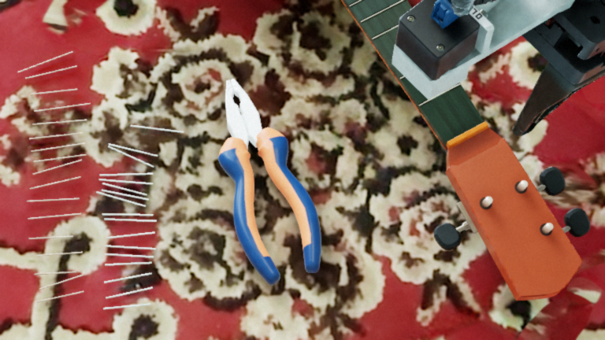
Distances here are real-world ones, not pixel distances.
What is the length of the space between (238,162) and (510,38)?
0.424 m

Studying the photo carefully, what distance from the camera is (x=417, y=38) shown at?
91.9 cm

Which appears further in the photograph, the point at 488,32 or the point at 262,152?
the point at 262,152

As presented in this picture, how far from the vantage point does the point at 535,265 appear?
4.174 ft

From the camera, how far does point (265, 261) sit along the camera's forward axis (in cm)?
131.3

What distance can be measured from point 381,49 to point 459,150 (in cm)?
9.2

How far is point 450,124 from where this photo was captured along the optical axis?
1.292 metres

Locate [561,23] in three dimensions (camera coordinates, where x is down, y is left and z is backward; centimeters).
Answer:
(-7.5, -13.2, -96.2)

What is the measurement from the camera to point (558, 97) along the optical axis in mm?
985

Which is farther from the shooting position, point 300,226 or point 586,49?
point 300,226

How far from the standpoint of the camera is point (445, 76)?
940mm

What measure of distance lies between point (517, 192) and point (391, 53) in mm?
132

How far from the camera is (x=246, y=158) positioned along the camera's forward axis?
134.5 centimetres

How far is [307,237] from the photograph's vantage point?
132.1cm

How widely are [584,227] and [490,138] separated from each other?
3.56 inches

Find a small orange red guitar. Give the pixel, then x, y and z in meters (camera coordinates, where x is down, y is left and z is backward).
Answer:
(516, 234), at (0.044, -0.145, -1.276)

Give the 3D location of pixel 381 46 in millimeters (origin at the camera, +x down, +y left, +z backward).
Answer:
(-86, -55, -1316)
